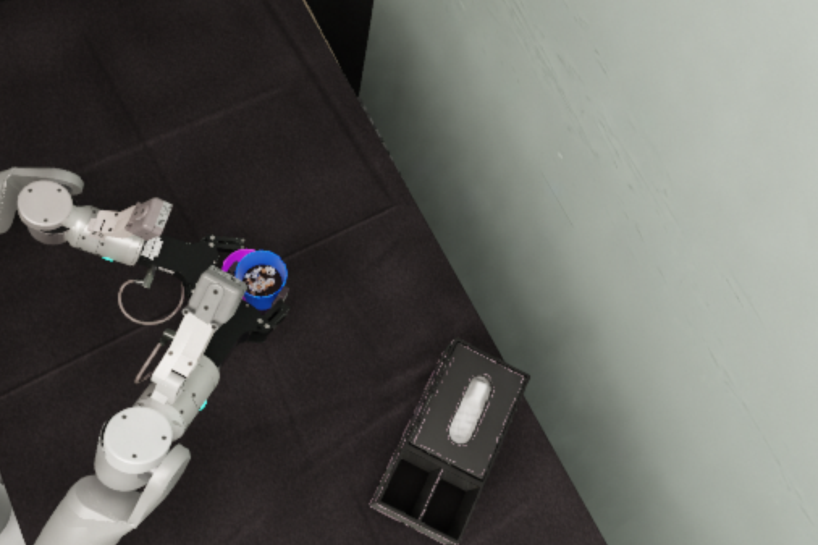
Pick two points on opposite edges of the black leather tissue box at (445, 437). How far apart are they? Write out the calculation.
Real size ≈ 14.0 cm
Edges: (409, 420), (494, 462)
Size in pixels = sqrt((494 - 409)^2 + (462 - 420)^2) = 95 px
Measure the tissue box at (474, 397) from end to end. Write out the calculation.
Real size ≈ 16.4 cm
Edges: (444, 462), (493, 360)
Size in pixels = sqrt((493 - 444)^2 + (462 - 360)^2) = 113 px
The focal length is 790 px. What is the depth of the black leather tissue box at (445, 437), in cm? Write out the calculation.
Depth = focal length * real size / size in pixels = 790 * 14.0 / 95 = 116.4 cm
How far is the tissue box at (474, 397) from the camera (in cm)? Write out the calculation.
Depth = focal length * real size / size in pixels = 790 * 16.4 / 113 = 114.7 cm
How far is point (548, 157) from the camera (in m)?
1.426
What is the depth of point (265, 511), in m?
1.128
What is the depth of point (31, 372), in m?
1.126
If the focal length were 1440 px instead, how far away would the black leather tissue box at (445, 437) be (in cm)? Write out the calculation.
Depth = focal length * real size / size in pixels = 1440 * 14.0 / 95 = 212.2 cm
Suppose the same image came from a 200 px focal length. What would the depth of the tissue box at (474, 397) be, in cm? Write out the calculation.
Depth = focal length * real size / size in pixels = 200 * 16.4 / 113 = 29.0 cm
